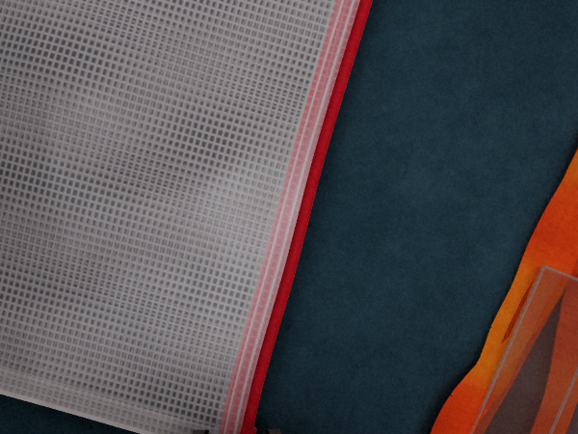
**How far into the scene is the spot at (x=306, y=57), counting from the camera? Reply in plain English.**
Measured from the camera, the spot at (x=306, y=57) is 21.6 cm away.

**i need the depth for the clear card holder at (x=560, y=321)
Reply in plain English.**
The clear card holder at (x=560, y=321) is at a depth of 22.6 cm.

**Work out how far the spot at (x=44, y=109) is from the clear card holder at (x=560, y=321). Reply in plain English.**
A string stretched from the spot at (x=44, y=109) to the clear card holder at (x=560, y=321) would measure 23.9 cm.

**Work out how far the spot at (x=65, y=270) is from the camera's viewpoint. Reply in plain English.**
From the lens, the spot at (x=65, y=270) is about 19.8 cm away.

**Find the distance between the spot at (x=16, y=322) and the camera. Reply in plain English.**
Along the camera's viewing axis, the spot at (x=16, y=322) is 19.5 cm out.

